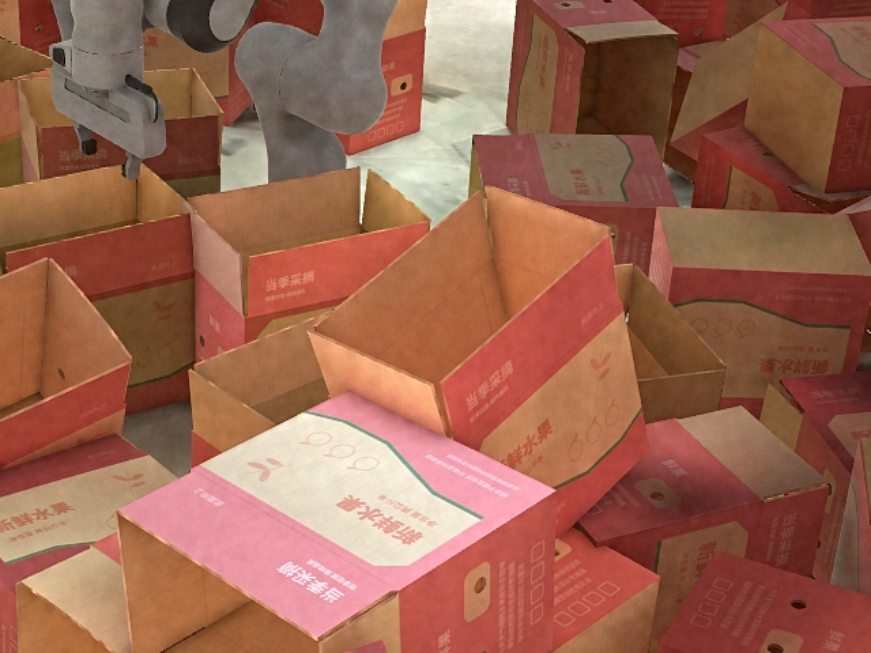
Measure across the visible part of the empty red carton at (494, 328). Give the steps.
True size ≈ 31.6 cm
Endpoints: (389, 264), (645, 420)
Size in the image = √((645 - 389)² + (420 - 264)²) = 300 px
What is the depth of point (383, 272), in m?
1.825
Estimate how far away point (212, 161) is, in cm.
270.8
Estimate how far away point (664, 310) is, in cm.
227.8
